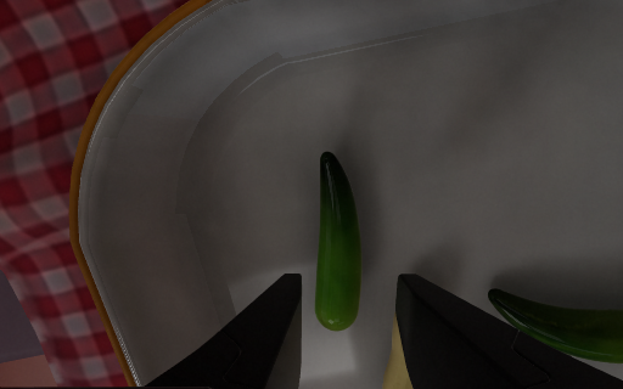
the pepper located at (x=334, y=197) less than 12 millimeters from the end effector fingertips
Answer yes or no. no
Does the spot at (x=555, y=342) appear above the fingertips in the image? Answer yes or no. No.
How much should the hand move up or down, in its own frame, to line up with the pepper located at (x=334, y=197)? The gripper's vertical error to the pepper located at (x=334, y=197), expressed in its own frame, is 20 millimeters up.
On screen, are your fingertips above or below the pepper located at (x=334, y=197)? In the image, the fingertips are below the pepper located at (x=334, y=197).
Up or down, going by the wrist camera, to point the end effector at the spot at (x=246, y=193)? It has to go up to point at the spot at (x=246, y=193).
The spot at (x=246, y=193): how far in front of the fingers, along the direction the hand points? Around 24 millimeters to go.
